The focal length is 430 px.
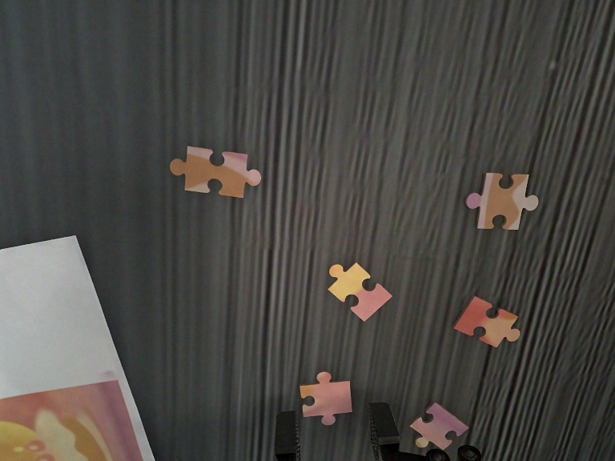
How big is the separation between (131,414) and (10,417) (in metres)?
0.051

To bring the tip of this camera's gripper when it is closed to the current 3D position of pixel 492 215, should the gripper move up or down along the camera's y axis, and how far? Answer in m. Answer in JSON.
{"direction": "up", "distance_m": 0.084}

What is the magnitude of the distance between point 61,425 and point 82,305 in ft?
0.193

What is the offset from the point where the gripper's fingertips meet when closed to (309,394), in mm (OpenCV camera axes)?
(-10, -10, 12)

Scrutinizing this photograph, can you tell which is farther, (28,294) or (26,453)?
(26,453)

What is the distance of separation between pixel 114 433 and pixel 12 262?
8.3cm

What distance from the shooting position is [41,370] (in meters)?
0.172

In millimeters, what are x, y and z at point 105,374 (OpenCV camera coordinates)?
(-82, 58, 172)

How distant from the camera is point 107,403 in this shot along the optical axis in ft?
0.580

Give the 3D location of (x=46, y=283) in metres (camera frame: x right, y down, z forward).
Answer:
(-0.098, 0.020, 0.161)

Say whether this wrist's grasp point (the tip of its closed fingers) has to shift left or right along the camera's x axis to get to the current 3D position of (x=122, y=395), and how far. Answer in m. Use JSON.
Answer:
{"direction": "left", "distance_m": 0.087}

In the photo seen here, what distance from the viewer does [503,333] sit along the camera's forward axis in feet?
0.565

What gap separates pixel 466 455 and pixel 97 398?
0.472ft

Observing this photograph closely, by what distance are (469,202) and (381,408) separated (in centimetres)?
8.5

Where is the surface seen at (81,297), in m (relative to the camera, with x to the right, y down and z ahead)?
(-0.086, 0.026, 0.163)

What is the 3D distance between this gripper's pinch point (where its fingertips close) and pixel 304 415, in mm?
19

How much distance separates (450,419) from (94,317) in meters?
0.153

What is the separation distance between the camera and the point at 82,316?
0.165 m

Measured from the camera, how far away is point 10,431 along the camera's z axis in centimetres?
18.0

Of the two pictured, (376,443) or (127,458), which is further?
(127,458)

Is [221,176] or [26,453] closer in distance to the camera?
[221,176]

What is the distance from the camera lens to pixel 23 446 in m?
0.183

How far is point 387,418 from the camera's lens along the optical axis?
15.8 centimetres

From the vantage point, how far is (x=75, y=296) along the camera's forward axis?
0.163m

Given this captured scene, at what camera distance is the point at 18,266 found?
6.24 inches
